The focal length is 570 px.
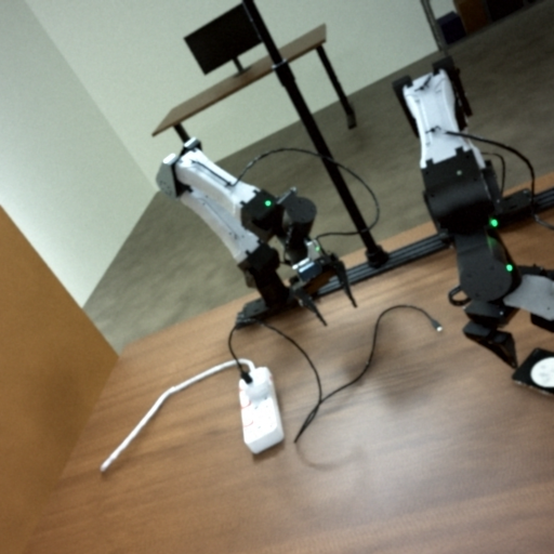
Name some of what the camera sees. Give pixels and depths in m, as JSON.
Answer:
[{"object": "white power strip", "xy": [262, 421], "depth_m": 1.007}, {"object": "white usb charger", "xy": [263, 377], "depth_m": 1.066}]

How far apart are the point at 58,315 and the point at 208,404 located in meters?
0.501

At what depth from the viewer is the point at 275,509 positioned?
875 mm

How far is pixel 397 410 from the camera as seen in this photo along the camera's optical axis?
2.989 feet

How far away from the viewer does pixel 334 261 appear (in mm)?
1051

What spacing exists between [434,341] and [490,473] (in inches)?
11.45

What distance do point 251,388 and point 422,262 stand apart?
0.456 m

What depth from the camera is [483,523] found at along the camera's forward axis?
0.697m

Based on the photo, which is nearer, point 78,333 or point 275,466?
point 275,466

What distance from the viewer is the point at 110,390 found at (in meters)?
1.449

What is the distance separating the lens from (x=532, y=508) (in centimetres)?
68.1

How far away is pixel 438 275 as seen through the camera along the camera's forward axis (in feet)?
3.752

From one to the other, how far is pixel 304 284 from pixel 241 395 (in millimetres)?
252

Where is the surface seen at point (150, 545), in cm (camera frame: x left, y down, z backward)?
(21.0, 44.8, -94.5)

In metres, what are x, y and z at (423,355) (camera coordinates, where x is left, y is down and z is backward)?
(-0.254, 0.136, -0.982)

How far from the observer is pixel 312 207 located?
1029mm

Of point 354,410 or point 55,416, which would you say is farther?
point 55,416

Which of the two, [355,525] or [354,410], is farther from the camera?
[354,410]
